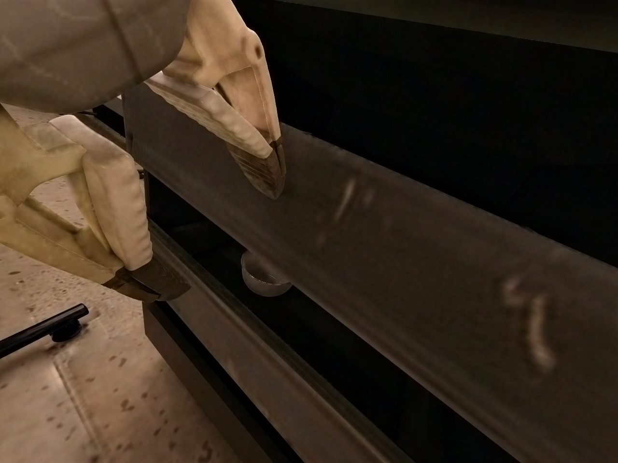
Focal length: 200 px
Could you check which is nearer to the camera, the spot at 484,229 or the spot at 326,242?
The spot at 484,229
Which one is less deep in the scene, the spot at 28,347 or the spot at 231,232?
The spot at 231,232
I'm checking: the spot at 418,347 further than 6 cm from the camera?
Yes
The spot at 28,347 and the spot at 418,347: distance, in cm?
Around 95.6 cm
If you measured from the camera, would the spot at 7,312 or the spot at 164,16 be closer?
The spot at 164,16
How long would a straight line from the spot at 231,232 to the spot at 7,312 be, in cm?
Around 90.7 cm
